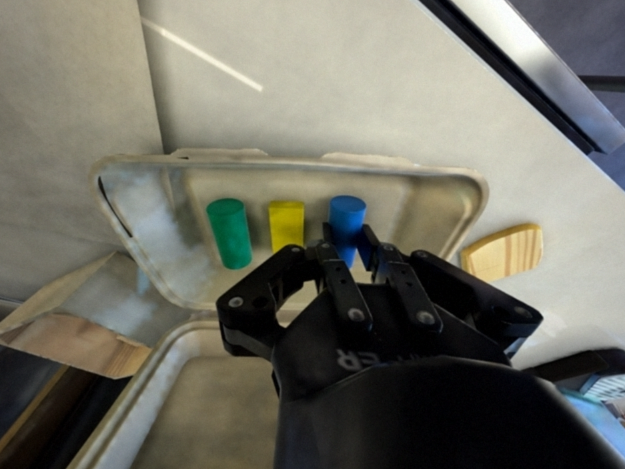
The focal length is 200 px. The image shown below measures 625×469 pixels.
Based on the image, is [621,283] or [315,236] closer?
[315,236]

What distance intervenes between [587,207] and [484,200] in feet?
0.46

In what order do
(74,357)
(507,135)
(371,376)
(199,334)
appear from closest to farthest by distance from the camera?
(371,376), (507,135), (199,334), (74,357)

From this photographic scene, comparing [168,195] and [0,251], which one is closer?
[168,195]

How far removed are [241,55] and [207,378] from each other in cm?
23.8

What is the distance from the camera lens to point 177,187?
0.16 meters

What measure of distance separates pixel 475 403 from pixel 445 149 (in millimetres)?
161

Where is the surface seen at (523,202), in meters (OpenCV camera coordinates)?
(0.180, -0.026, 0.177)

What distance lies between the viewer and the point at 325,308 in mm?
83

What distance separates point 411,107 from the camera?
134 millimetres

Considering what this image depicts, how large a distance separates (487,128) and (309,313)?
6.64 inches

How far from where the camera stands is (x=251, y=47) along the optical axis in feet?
0.38

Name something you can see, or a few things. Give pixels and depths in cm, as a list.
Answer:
- green toy block [235,252]: 16.8 cm
- light wooden block [499,256]: 20.4 cm

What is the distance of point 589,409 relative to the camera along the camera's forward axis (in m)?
0.39

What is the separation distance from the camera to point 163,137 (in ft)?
0.46

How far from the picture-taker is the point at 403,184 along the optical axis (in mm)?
164

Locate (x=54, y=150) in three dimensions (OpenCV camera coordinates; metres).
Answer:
(-0.182, -0.058, 0.144)

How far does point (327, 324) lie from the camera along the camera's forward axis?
0.249 feet
